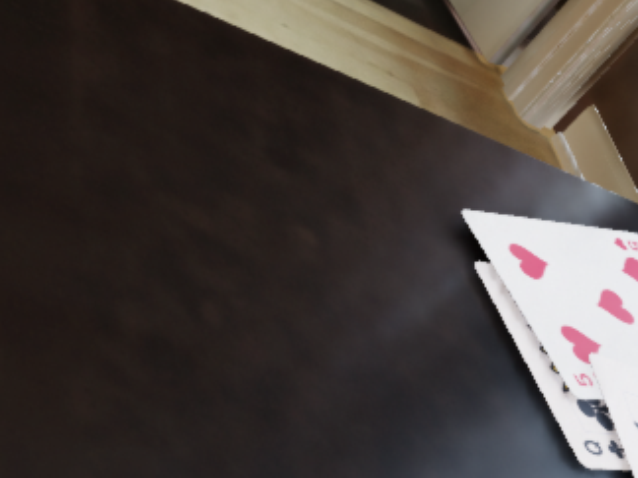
As far as I can tell, the playing card at (593, 425) is 0.332 m from the camera.
Between the point at (46, 400) and the point at (453, 374), the one lying at greater depth is the point at (453, 374).
The point at (209, 272) is at a depth of 0.288 m.
As far as I can tell, the point at (99, 136) is 0.298 m from the camera.
Along the optical axis, the point at (430, 160) is offset behind the point at (384, 421) by 0.095 m.
The point at (199, 339) appears at a camera distance of 0.271 m.
